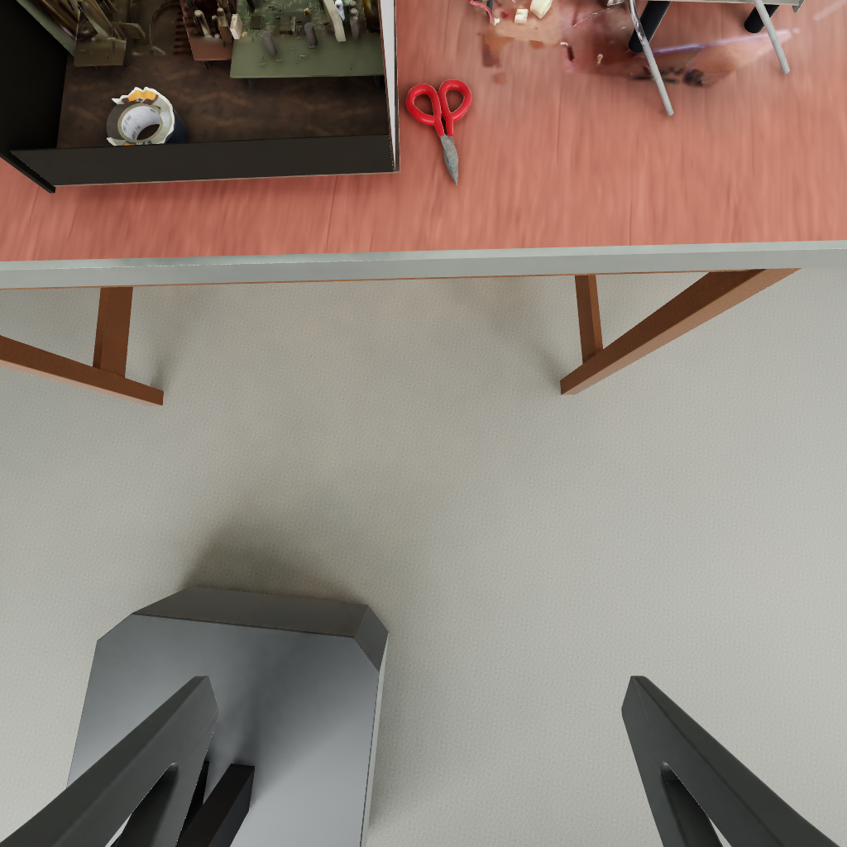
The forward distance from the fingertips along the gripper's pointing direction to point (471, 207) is 358 mm.
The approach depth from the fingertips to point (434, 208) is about 357 mm.
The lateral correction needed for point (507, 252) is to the right.
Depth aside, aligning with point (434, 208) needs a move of 12 mm right and 152 mm up.
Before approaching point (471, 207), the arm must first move 48 mm right and 153 mm up.
